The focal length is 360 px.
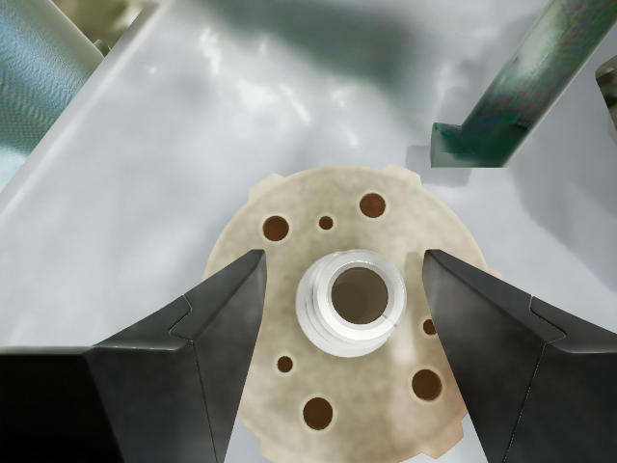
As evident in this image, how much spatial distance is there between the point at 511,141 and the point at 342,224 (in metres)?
0.061

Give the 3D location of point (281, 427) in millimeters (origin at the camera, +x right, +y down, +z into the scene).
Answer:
(-8, 60, 110)

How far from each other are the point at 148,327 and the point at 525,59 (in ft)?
0.399

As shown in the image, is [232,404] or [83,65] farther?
[83,65]

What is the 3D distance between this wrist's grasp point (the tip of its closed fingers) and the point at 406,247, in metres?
0.026

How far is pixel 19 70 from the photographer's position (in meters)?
0.226

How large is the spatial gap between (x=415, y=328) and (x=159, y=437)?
8.6 cm

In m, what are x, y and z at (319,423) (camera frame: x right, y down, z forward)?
(0.004, 0.061, 0.115)

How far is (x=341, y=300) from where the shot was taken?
118 millimetres

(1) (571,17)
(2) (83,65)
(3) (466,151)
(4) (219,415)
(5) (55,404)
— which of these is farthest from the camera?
(2) (83,65)

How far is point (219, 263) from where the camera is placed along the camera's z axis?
0.122 m

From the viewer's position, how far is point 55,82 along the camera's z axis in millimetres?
253

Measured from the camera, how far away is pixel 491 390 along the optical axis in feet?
0.244

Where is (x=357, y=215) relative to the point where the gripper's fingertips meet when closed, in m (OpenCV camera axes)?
(0.006, -0.016, 0.015)

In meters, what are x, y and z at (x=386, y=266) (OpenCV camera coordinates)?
(0.019, 0.009, 0.089)

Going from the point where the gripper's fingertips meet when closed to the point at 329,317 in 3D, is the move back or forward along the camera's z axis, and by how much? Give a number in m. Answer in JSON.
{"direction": "back", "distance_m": 0.026}

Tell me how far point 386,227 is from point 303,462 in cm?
7.8

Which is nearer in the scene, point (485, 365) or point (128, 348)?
point (128, 348)

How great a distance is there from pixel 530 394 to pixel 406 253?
6.4 centimetres

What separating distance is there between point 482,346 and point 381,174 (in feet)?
0.232

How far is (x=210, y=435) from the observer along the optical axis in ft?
0.230

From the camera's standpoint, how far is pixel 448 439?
10.9 cm

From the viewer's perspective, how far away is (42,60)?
0.242 metres

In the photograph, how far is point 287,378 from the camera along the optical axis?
113 mm

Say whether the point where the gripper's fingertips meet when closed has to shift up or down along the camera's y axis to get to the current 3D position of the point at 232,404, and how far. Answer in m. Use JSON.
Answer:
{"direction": "down", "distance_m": 0.029}

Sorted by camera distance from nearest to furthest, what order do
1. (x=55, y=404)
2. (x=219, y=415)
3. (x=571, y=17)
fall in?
(x=55, y=404)
(x=219, y=415)
(x=571, y=17)

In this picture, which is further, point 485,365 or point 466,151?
point 466,151
